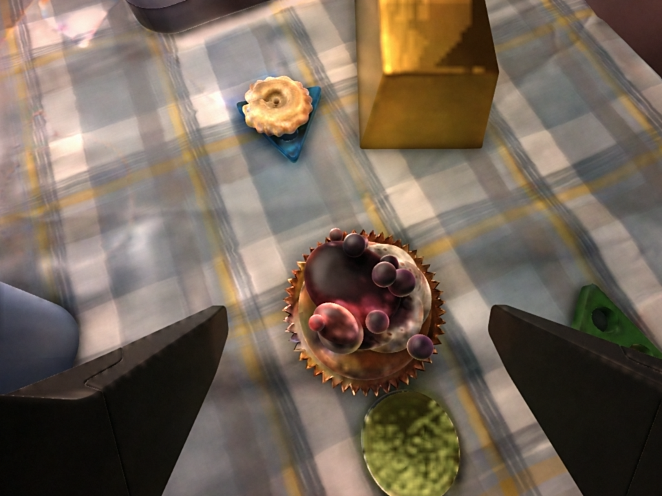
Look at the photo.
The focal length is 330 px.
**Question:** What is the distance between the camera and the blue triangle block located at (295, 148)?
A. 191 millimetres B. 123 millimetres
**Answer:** A.

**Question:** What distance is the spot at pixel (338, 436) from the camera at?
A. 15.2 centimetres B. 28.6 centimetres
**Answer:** A.

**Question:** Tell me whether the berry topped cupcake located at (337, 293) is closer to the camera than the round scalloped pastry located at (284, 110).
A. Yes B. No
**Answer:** A.

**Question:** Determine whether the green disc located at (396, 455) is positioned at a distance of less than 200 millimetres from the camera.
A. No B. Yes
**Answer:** B.

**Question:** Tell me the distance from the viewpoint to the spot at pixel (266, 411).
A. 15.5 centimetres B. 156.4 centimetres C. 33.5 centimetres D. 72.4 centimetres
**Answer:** A.

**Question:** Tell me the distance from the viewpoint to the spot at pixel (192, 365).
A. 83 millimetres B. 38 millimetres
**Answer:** A.

